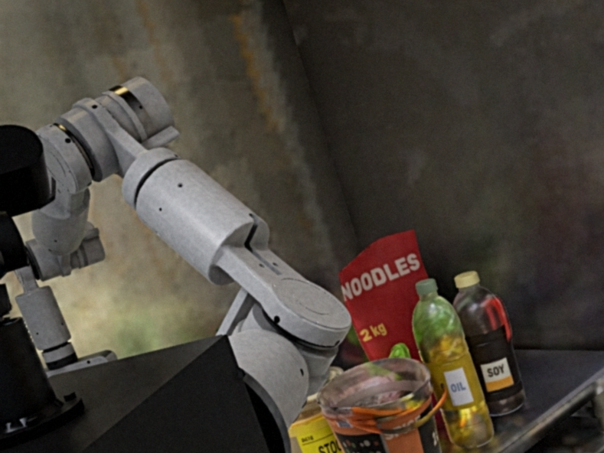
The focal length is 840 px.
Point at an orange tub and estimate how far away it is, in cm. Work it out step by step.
Position in the image: (386, 431)
Opposite edges: (342, 451), (446, 397)
Size in pixels = sqrt((446 - 342)^2 + (451 - 397)^2) = 117 px
Real size: about 17.7 cm
Distance = focal length * real size / size in pixels = 840 * 17.7 / 117 = 127.1 cm
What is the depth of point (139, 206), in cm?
96.7
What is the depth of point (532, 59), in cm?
148.4
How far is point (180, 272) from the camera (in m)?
1.702
